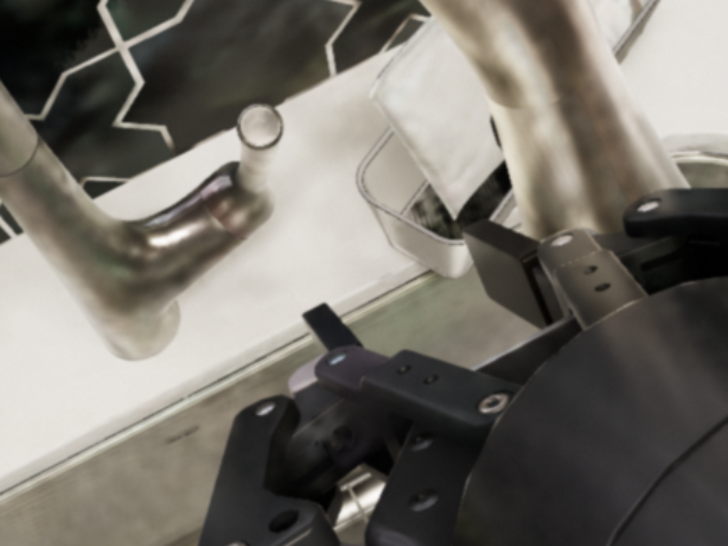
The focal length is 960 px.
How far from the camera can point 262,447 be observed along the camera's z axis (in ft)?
0.595

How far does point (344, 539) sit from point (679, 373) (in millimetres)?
631

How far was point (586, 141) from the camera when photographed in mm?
218

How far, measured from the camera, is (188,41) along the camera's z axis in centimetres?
50.2

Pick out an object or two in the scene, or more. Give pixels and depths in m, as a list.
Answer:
- faucet (78,250): 0.425 m

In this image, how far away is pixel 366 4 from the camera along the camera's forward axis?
1.806 feet

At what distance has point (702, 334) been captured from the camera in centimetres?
11.0

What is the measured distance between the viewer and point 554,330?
18.1 cm

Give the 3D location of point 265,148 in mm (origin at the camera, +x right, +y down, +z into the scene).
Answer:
(-39, -49, 378)

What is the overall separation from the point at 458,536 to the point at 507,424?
0.63 inches

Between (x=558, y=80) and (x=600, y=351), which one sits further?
(x=558, y=80)

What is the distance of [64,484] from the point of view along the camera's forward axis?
0.530m

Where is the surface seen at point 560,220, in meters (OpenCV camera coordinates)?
(0.047, -0.013, 0.238)

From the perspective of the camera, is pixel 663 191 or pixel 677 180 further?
pixel 677 180

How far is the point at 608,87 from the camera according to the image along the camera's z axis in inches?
8.41

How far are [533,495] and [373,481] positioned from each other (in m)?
0.622

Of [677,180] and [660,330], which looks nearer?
[660,330]
